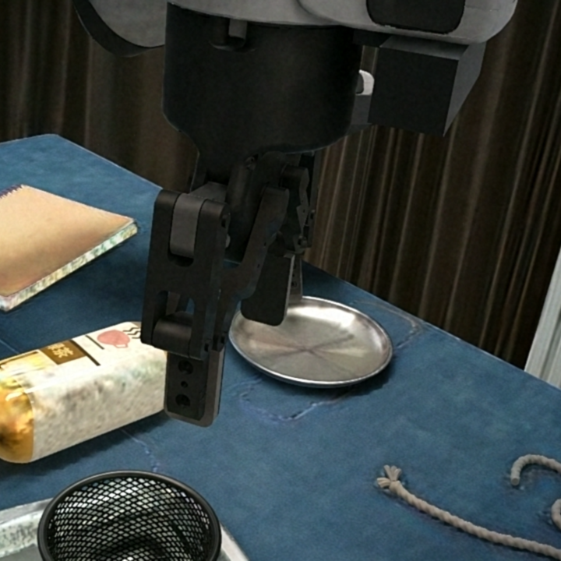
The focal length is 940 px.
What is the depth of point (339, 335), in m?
0.814
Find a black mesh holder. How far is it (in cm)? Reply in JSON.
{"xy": [47, 551], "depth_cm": 43.3}
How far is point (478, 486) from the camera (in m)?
0.655
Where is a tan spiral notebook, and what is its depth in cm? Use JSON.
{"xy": [41, 231], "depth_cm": 91.5}
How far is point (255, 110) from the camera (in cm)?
33.1
